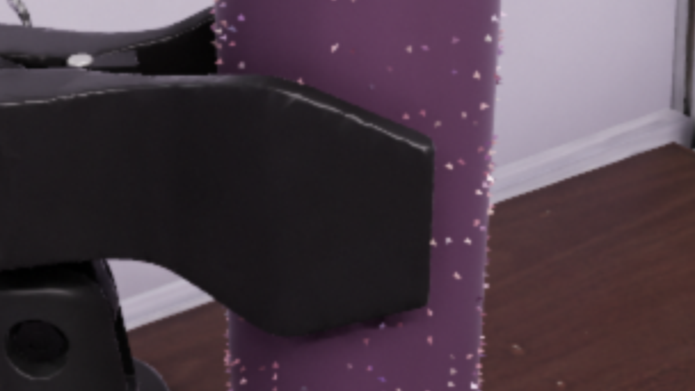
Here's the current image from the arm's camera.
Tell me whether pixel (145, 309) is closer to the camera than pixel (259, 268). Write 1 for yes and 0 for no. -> 0
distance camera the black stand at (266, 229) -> 0.176 m
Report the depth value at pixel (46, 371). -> 0.200 m
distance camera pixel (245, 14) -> 0.170 m
